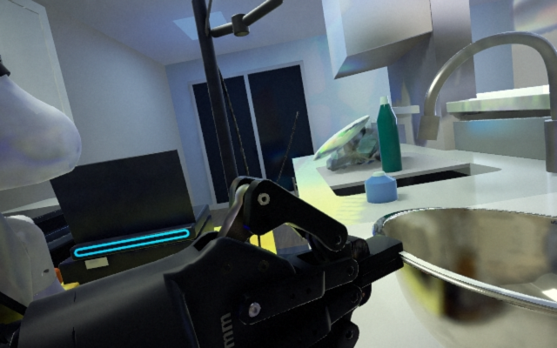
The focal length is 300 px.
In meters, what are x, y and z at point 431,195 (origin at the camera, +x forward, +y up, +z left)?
(0.658, -0.046, -0.330)

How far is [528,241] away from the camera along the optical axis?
10.45 inches

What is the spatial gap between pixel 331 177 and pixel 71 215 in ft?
2.64

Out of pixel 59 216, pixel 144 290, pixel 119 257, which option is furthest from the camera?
pixel 59 216

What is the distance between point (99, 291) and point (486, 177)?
0.83 meters

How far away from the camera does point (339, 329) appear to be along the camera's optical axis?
15.7 centimetres

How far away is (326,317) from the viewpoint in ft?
0.47

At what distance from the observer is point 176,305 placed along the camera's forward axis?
10.3 centimetres

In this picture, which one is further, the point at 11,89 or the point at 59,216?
the point at 59,216

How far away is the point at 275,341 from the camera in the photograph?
0.430ft

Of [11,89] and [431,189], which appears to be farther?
[431,189]

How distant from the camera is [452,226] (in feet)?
0.94

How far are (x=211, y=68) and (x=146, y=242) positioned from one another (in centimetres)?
53.2

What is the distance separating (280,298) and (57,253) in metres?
1.60

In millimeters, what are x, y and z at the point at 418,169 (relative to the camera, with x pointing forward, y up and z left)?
(957, 15, -438)

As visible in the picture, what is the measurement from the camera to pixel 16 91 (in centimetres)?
38.3

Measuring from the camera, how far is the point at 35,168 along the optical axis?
1.278 ft
